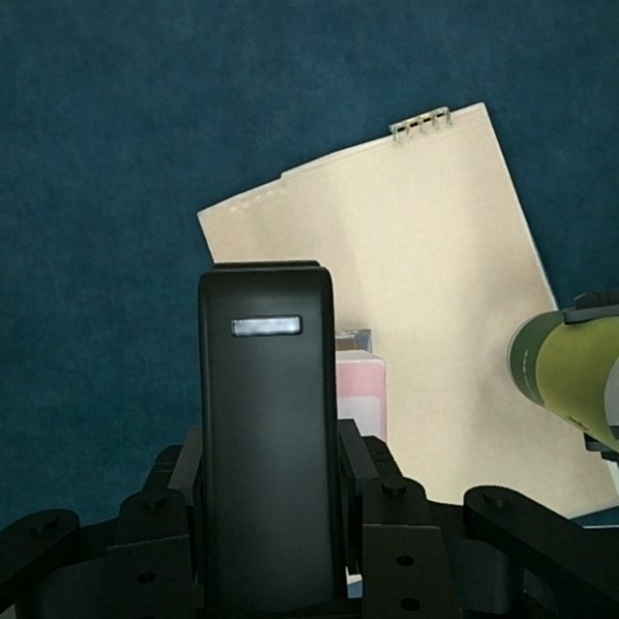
Between pixel (474, 611) and pixel (612, 469), the greater distance from the camera belongs to pixel (612, 469).
Between the black stapler near (256, 528) and pixel (381, 395), the greater distance from the camera belongs to pixel (381, 395).
Between pixel (550, 350) and pixel (481, 545), the greater distance from the camera belongs to pixel (550, 350).
The black stapler near (256, 528) and pixel (481, 545) are 0.04 meters apart.
Straight-line distance, pixel (34, 545) to pixel (612, 469): 0.41 meters.
Pixel (34, 545) appears at a camera distance of 0.09 meters.
By my estimate, pixel (279, 564) is 0.11 meters from the camera.
